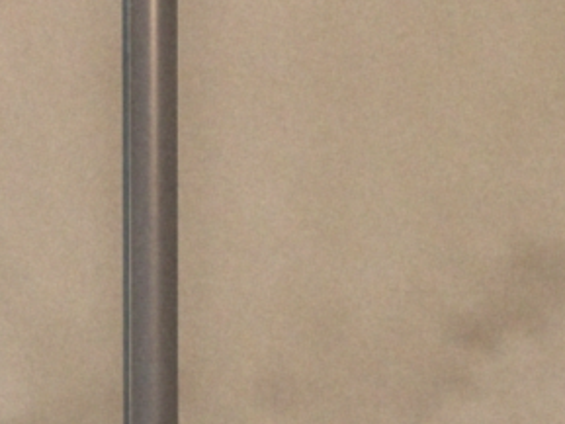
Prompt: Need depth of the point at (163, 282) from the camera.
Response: 18.2 centimeters

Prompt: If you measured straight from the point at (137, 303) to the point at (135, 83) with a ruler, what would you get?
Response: 2.8 centimeters

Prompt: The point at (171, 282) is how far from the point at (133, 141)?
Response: 1.9 centimeters

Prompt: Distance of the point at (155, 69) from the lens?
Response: 18.2 centimeters

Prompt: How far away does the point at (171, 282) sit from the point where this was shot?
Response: 18.3 centimeters

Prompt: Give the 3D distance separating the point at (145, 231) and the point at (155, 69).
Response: 2.1 centimeters

